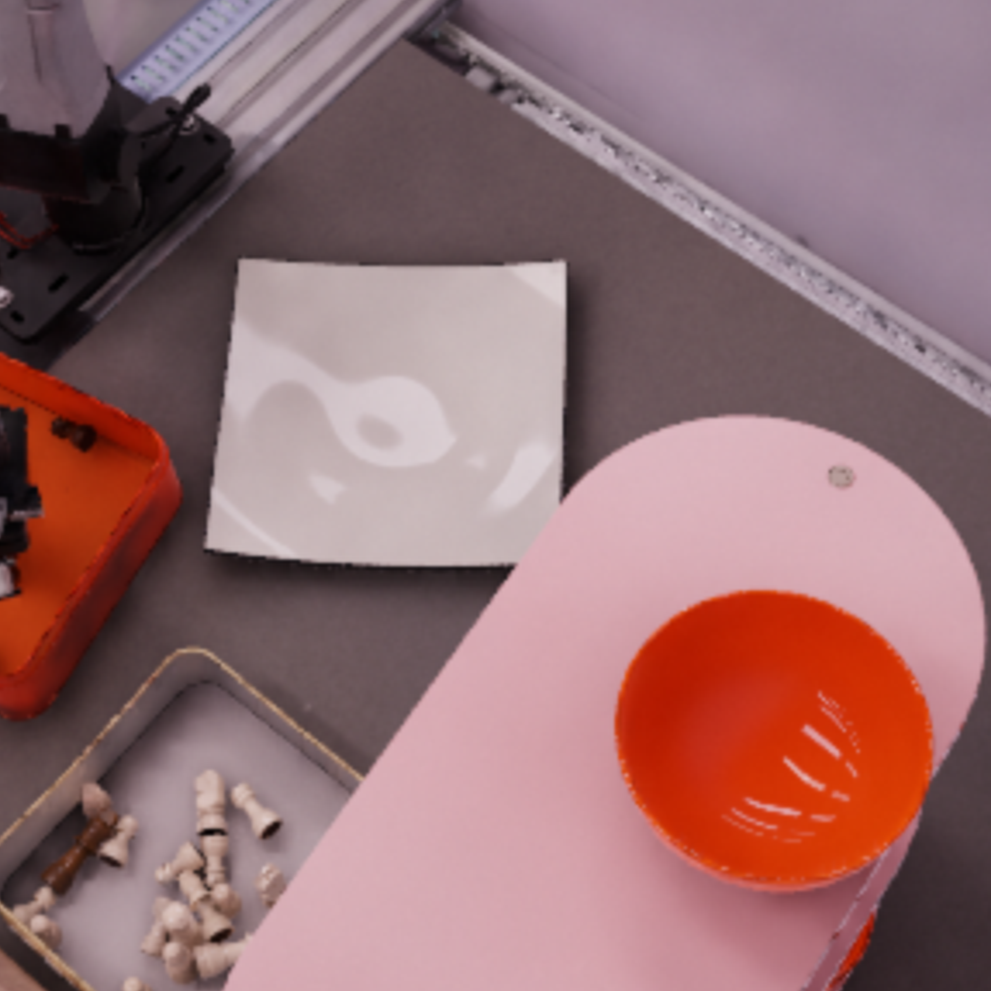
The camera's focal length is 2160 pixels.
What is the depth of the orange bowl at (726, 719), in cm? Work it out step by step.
Real span ≈ 11.3 cm
Opposite edges: (614, 740), (931, 740)
Apparent span = 931 - 614 = 317 px
Distance = focal length × real span / apparent span = 2160 × 11.3 / 317 = 77.0 cm
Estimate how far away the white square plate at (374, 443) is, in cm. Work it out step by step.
Real span ≈ 21.2 cm
Opposite edges: (221, 411), (565, 417)
Apparent span = √((565 - 221)² + (417 - 411)²) = 344 px
Distance = focal length × real span / apparent span = 2160 × 21.2 / 344 = 133.1 cm
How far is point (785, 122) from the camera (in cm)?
134.4
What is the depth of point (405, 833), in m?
0.842
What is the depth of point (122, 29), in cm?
153.8
